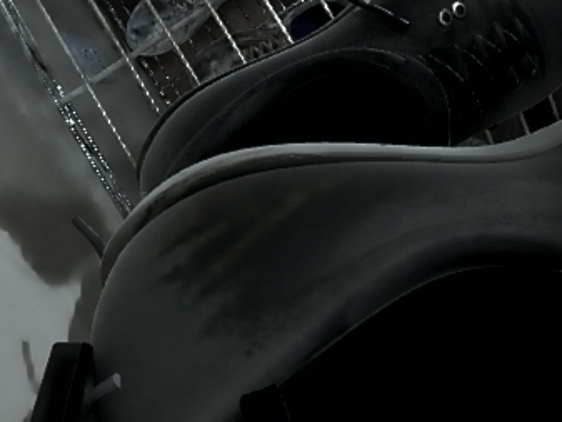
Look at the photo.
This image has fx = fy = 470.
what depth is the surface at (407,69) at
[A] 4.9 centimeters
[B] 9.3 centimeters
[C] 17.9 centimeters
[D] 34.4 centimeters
[C] 17.9 centimeters

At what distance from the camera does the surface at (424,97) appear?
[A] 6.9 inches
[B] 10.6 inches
[A] 6.9 inches

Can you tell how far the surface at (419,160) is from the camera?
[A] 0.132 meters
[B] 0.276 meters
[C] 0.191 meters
[A] 0.132 meters

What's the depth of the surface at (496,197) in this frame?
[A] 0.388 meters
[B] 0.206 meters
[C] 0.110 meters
[C] 0.110 meters

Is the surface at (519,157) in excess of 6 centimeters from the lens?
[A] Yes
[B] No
[A] Yes

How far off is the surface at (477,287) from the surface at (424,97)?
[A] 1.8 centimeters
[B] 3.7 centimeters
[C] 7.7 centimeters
[C] 7.7 centimeters

